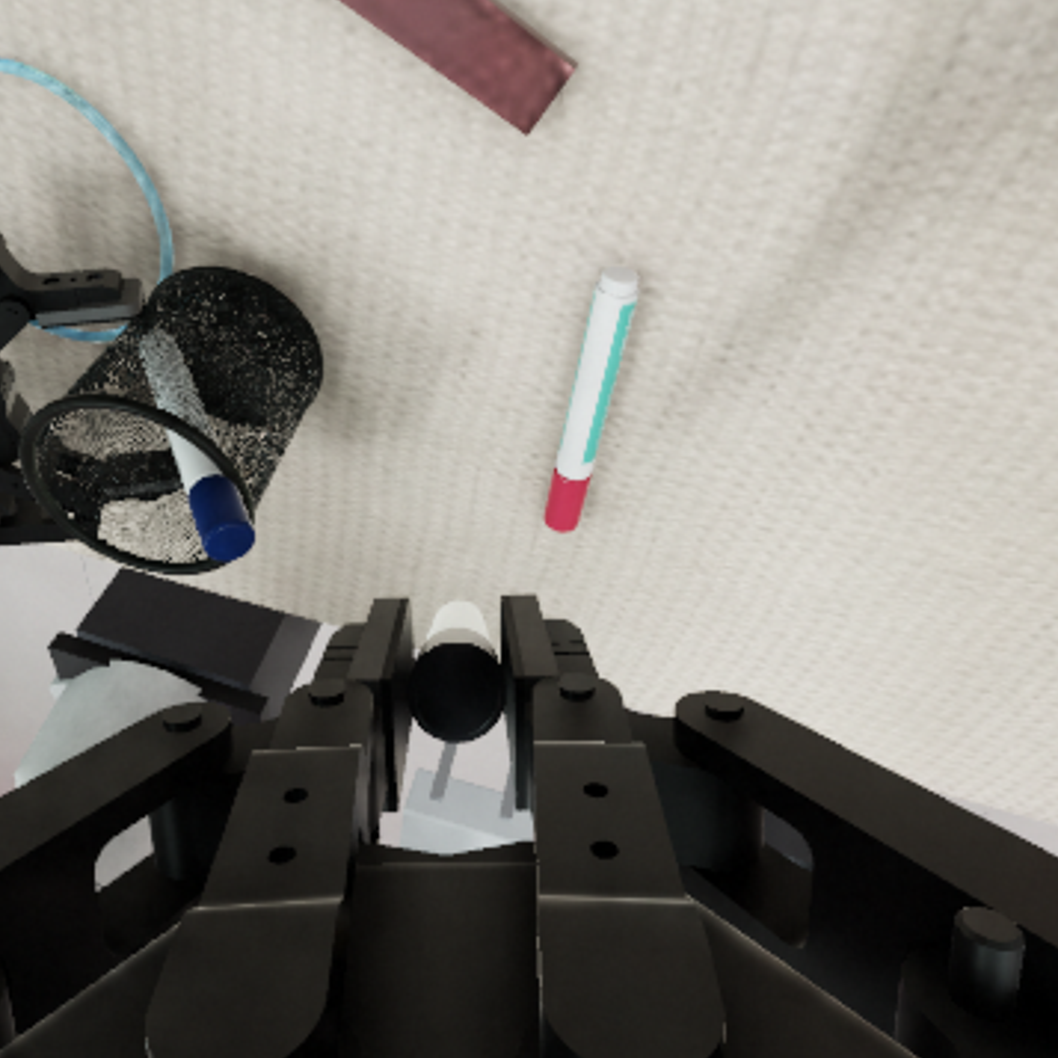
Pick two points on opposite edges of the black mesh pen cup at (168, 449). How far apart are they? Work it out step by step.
Actual size ≈ 13.1 cm
Edges: (81, 541), (301, 311)
Size in the image = √((301 - 81)² + (541 - 311)²) = 318 px
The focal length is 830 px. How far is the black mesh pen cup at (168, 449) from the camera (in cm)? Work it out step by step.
Depth = focal length · actual size / size in the image = 830 · 13.1 / 318 = 34.2 cm
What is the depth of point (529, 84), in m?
0.276
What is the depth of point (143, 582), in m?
0.661
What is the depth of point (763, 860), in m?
0.107
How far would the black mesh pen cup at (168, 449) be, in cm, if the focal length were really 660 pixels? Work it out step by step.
Depth = focal length · actual size / size in the image = 660 · 13.1 / 318 = 27.2 cm
